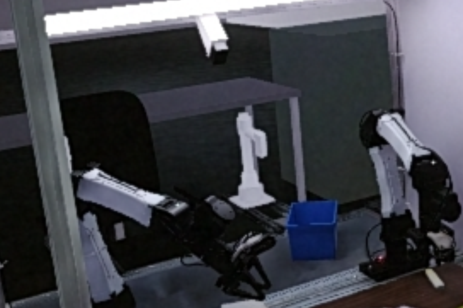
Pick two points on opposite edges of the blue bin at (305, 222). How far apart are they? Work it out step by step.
True span ≈ 14.3 cm
Edge pixels: (287, 231), (337, 231)
Span in pixels = 337 - 287 = 50 px
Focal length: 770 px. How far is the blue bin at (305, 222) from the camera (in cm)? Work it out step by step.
Depth = focal length × true span / span in pixels = 770 × 14.3 / 50 = 220.2 cm
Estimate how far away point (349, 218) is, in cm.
260.3
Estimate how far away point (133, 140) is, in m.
3.327
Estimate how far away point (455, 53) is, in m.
2.130
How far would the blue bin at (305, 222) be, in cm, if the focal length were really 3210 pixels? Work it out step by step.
Depth = focal length × true span / span in pixels = 3210 × 14.3 / 50 = 918.1 cm
